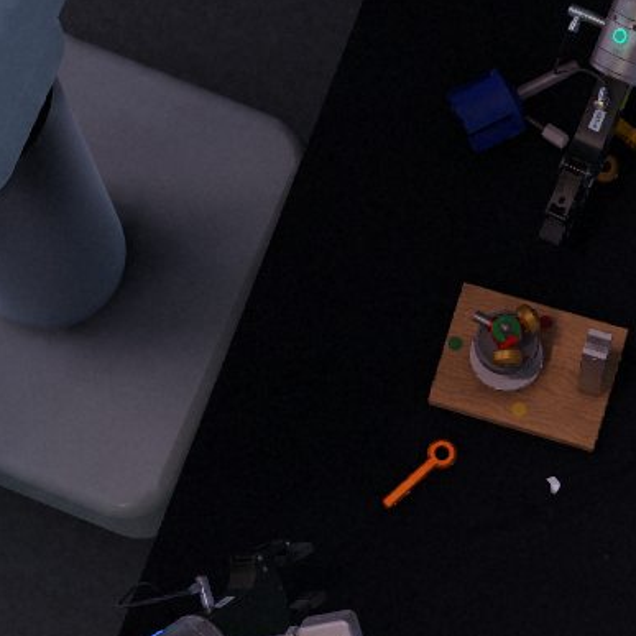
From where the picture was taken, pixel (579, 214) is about 2.34 m away.
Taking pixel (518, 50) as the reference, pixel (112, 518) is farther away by 0.44 m.
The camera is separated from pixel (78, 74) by 2.89 m.
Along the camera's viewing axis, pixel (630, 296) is 2.32 m out.
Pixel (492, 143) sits 2.32 m from the camera.
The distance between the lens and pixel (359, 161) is 2.36 m.
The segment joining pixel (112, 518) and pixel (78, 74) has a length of 0.49 m.
